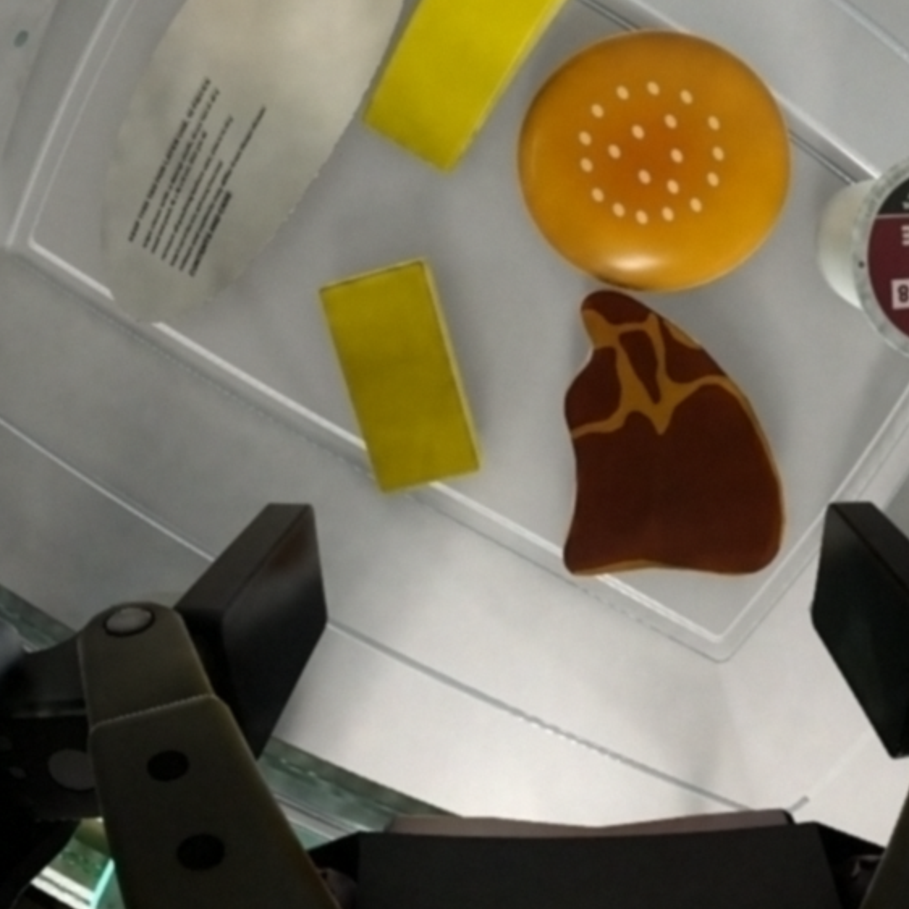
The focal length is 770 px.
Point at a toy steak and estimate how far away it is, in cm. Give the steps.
Pixel: (646, 427)
Endpoints: (569, 431), (763, 431)
Apparent size = 763 - 569 = 194 px
Real size ~ 5.4 cm
Depth = focal length * real size / apparent size = 770 * 5.4 / 194 = 21.4 cm
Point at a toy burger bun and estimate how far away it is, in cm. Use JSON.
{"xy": [670, 175], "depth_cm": 18.2}
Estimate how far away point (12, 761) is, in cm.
6.1
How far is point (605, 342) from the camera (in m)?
0.201
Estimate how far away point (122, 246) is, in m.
0.199
